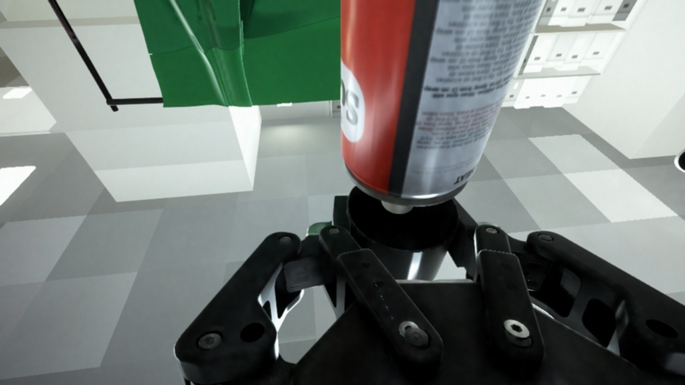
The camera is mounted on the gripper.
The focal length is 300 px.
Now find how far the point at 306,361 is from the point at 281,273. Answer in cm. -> Straight line: 4.8 centimeters.
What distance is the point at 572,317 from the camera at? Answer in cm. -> The depth is 10.6 centimeters.
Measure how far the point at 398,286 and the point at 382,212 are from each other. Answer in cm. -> ~9.7 centimeters
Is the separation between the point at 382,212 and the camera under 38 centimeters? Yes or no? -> Yes
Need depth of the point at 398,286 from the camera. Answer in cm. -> Close to 8.6 centimeters.
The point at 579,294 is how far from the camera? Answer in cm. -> The camera is 10.3 centimeters from the point at 579,294.
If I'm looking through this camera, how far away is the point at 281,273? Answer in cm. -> It's 11.6 centimeters away.
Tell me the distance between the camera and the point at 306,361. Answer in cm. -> That's 7.1 centimeters.
